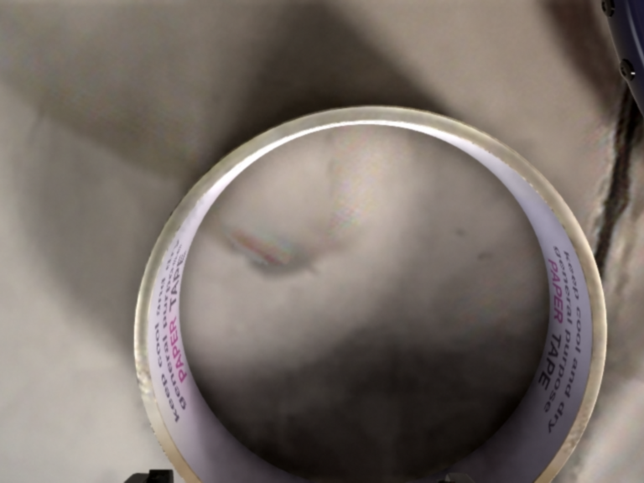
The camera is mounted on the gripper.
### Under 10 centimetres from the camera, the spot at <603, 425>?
No

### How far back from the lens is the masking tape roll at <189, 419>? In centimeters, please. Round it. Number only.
13

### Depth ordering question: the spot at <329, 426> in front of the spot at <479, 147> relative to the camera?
No

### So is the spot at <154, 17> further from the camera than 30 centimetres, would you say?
No

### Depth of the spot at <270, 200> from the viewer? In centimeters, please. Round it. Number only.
14

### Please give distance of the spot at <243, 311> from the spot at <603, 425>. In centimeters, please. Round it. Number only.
8

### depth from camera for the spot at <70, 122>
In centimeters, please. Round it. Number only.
14

